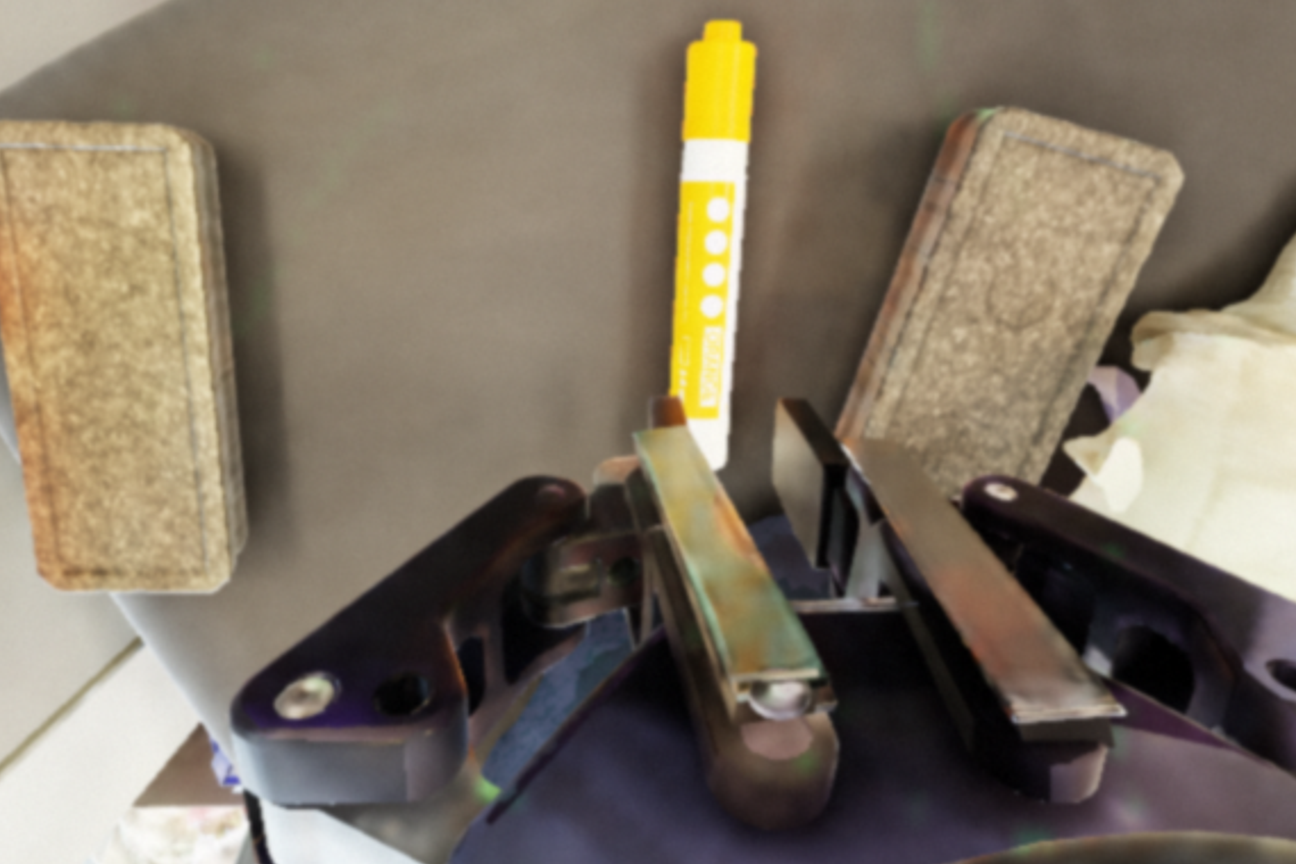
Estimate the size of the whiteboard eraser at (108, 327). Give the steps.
Physical size ≈ 12.4 cm
Opposite edges: (91, 122), (132, 590)
Size in pixels = sqrt((132 - 91)^2 + (590 - 122)^2) = 470 px
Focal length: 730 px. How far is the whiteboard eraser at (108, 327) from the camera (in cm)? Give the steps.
Depth = focal length * physical size / size in pixels = 730 * 12.4 / 470 = 19.3 cm
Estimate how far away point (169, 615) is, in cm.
23.8
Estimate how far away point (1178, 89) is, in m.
0.19
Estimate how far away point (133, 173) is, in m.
0.18
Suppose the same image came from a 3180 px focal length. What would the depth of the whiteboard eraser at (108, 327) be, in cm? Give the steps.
Depth = focal length * physical size / size in pixels = 3180 * 12.4 / 470 = 83.9 cm
